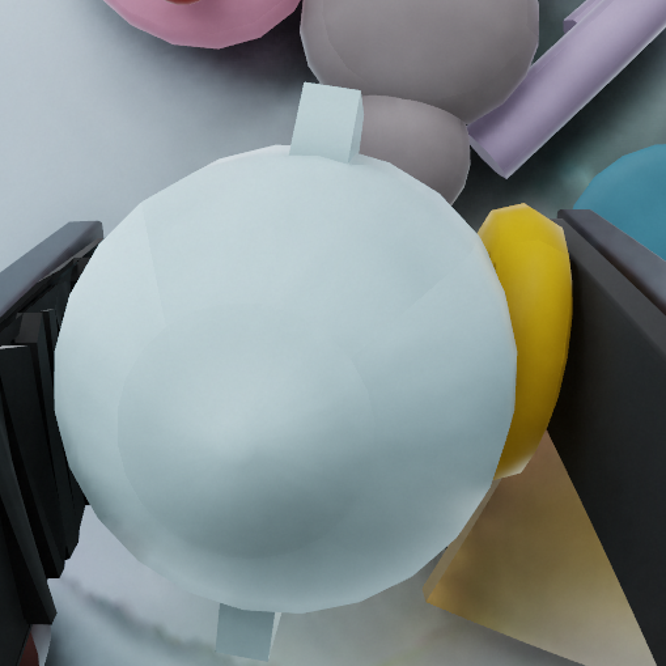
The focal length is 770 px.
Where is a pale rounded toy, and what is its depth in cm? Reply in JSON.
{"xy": [355, 416], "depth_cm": 3.4}
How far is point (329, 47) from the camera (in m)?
0.10
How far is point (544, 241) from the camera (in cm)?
6.2
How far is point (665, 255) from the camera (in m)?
0.11
